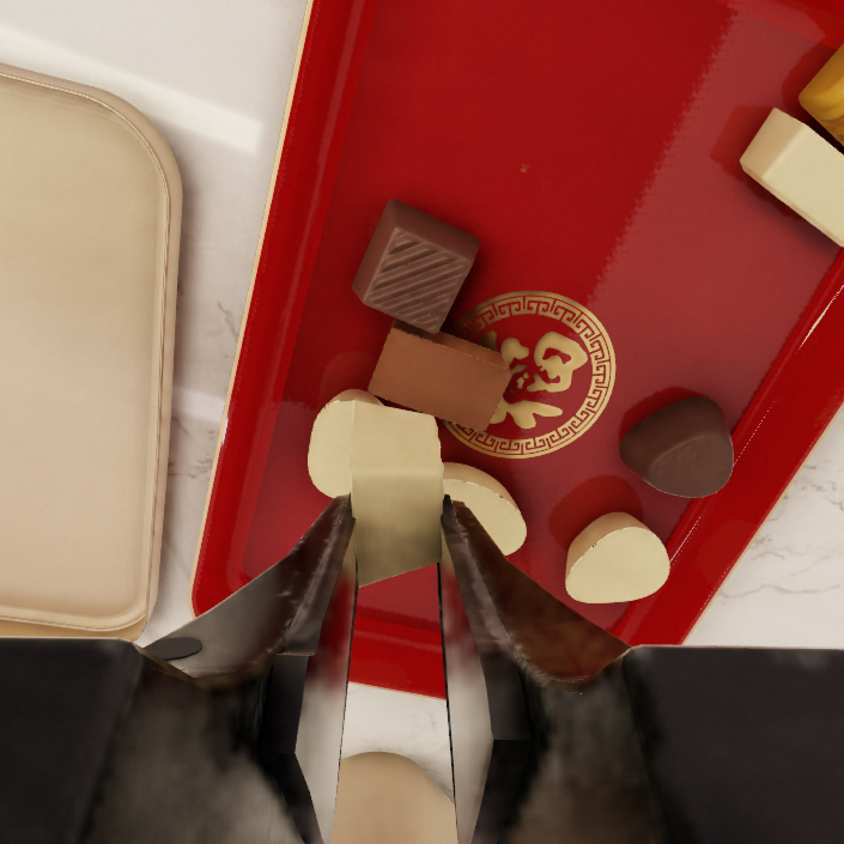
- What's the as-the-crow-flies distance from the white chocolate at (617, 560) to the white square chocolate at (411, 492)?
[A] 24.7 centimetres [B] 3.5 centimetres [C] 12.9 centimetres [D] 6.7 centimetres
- C
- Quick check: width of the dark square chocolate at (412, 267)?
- 2.8 centimetres.
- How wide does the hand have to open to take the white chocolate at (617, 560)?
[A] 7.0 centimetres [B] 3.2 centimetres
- B
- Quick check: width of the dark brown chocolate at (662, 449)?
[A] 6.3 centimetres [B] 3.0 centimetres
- B
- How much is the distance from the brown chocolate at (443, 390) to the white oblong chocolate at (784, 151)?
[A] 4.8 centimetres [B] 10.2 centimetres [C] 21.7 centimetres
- B
